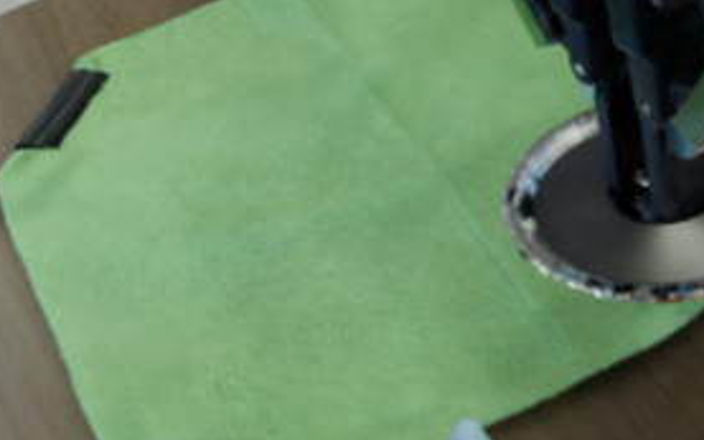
Compute the depth of the silver pot lid at pixel x=565, y=179 in camera coordinates.
Answer:
roughly 22.5 inches
Compute the depth of the spot at pixel x=641, y=49 in camera coordinates.
Answer:
roughly 19.4 inches
Compute the depth of the spot at pixel x=697, y=359 in camera coordinates.
Answer:
roughly 22.7 inches
Compute the depth of the spot at pixel x=240, y=164 in camera coordinates.
Answer:
roughly 27.7 inches
Compute the depth of the spot at pixel x=364, y=161 in camera coordinates.
Answer:
roughly 27.0 inches
Compute the depth of the spot at pixel x=77, y=405 in camera coordinates.
Answer:
roughly 24.7 inches
Quick one: depth of the spot at pixel x=372, y=115?
Answer:
roughly 27.8 inches
The spot at pixel x=334, y=171: less than 17 inches from camera?
Answer:
no
